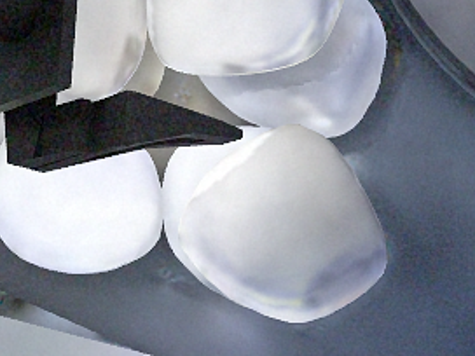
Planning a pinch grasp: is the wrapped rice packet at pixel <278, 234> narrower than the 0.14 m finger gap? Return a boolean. true
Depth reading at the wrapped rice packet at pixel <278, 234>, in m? roughly 1.23 m
